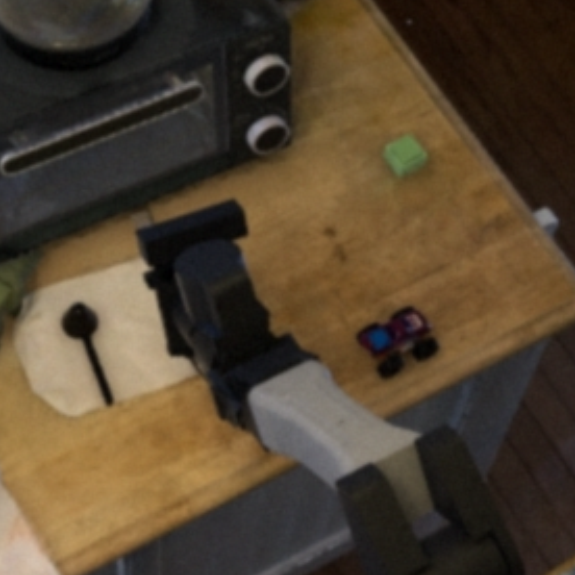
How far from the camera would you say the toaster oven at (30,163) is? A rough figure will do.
1.5 m
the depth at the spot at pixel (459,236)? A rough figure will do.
1.7 m
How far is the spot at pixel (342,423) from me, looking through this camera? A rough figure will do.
1.2 m
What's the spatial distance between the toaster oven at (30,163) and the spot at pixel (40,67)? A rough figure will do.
0.1 m
